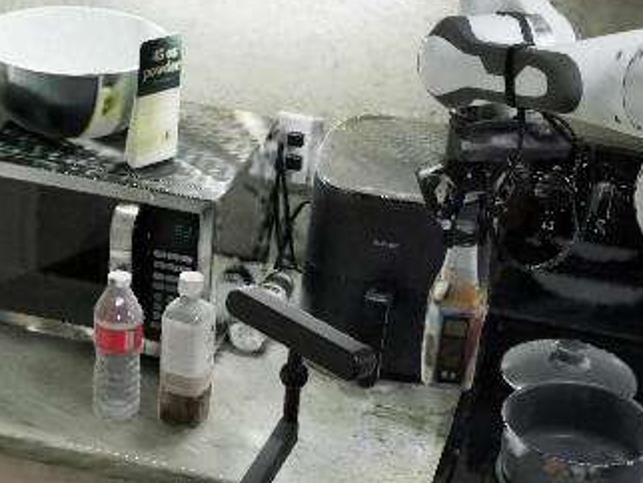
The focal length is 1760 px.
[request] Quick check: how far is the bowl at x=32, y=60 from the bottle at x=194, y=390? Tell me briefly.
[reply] roughly 0.61 m
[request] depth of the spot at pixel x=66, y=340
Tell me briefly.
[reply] Looks like 2.55 m.
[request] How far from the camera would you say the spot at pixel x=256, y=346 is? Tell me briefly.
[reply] Approximately 2.55 m.
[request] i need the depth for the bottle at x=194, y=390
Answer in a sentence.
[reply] That's 2.33 m.
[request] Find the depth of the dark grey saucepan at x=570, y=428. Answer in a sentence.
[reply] It's about 2.30 m away.
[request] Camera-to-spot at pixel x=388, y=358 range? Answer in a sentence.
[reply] I'd say 2.49 m.
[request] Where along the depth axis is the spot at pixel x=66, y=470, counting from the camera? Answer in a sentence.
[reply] It's about 2.37 m away.
